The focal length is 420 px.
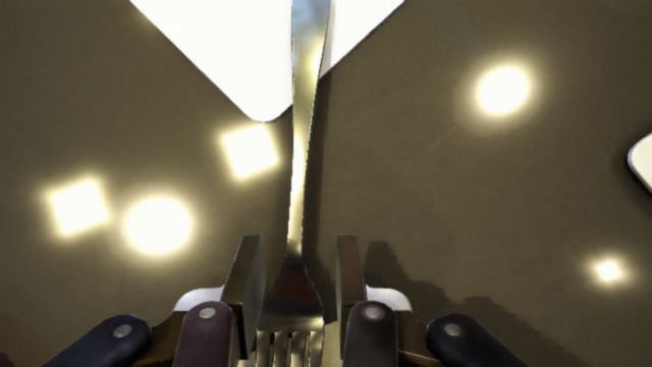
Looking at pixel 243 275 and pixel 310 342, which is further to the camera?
pixel 310 342

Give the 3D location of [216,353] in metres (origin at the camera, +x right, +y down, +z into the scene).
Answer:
(-0.024, 0.037, 0.092)

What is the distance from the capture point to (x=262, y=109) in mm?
188

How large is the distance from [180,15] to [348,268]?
0.472 ft

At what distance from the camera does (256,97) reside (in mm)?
189

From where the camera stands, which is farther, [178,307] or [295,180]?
[295,180]

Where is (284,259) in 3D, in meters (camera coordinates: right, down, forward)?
(-0.016, 0.030, 0.168)

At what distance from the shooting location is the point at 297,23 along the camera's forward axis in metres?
0.187

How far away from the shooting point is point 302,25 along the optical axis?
0.187 meters

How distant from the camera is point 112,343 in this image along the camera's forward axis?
0.310ft

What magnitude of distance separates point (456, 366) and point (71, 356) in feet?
0.275

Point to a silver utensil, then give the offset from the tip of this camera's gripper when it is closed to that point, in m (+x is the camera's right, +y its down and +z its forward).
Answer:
[311,21], offset (0.003, -0.099, 0.037)

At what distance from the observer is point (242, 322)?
0.114m

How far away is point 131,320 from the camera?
0.332 feet

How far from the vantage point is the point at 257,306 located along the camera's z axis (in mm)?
132

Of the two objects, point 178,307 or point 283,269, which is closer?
point 178,307

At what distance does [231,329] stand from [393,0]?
0.164 metres

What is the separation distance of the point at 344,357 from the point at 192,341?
0.035 meters
